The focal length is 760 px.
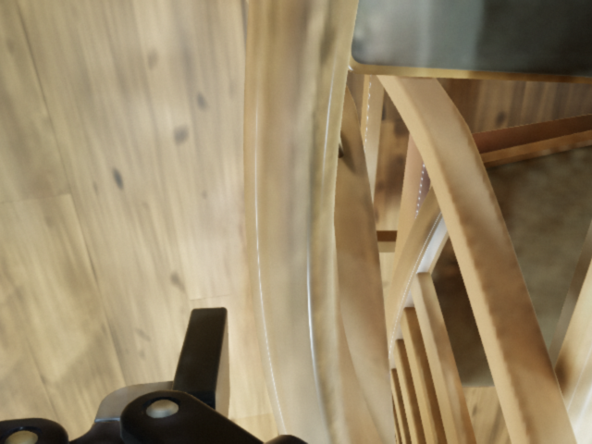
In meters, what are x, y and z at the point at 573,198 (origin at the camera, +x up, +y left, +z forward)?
(0.025, -0.294, 0.794)

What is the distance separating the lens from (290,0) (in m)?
0.156

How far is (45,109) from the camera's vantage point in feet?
3.737

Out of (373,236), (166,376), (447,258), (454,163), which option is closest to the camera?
(373,236)

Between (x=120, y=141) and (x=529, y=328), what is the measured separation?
83.4cm

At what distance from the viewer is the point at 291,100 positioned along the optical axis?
170 millimetres

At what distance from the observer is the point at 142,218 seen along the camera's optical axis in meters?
1.295

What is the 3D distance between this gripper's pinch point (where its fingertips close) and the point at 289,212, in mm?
43

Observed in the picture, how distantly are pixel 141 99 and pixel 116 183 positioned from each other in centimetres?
16.3

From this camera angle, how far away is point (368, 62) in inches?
25.86

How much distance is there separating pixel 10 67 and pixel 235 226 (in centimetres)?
45.1

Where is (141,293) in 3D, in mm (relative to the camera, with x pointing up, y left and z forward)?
(-132, 284, 1403)

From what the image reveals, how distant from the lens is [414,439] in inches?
26.85

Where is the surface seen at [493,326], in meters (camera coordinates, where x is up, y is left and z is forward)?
(-0.072, -0.136, 0.515)

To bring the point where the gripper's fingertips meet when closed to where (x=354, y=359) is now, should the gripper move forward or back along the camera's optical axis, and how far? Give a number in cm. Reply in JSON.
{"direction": "forward", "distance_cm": 27.1}

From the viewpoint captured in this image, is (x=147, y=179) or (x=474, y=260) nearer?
(x=474, y=260)

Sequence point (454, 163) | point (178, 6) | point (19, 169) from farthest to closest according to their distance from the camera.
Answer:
1. point (19, 169)
2. point (178, 6)
3. point (454, 163)

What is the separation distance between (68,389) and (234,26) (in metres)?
0.842

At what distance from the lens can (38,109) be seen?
1.137 m

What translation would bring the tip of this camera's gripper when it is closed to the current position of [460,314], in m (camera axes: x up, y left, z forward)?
(-0.086, -0.165, 0.712)

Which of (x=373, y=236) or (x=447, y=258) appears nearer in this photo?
(x=373, y=236)

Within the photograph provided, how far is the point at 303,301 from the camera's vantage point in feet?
0.688

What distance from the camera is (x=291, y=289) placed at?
8.14 inches

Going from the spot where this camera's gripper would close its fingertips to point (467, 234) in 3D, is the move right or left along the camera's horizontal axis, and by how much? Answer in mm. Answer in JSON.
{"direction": "right", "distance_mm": 106}

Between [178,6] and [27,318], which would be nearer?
[178,6]

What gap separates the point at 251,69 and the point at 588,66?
60.5 cm

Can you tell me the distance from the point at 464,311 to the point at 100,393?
36.82 inches
